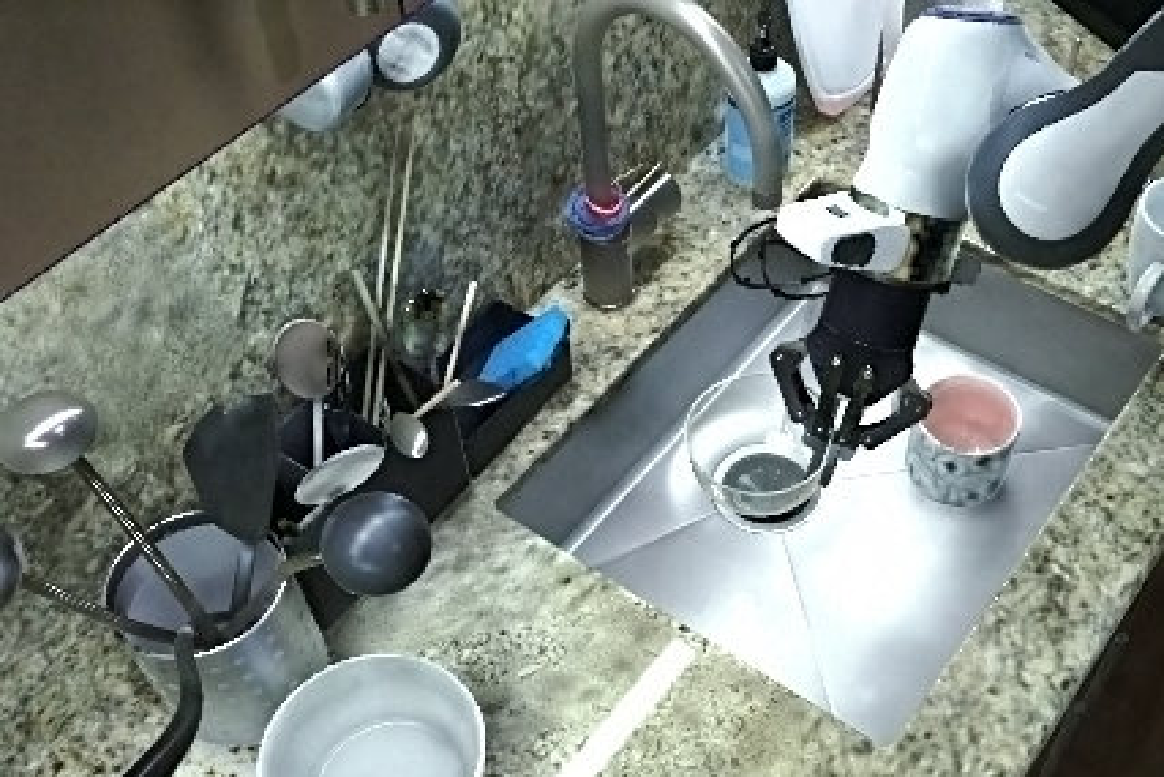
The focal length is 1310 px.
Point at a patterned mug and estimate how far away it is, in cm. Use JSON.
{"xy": [988, 421], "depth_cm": 130.3}
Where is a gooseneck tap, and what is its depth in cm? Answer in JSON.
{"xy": [751, 102], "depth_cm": 92.2}
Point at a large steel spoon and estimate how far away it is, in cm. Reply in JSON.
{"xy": [55, 421], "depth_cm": 76.7}
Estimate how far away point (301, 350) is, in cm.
98.3
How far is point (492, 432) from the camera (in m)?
1.101
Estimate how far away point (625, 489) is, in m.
1.301
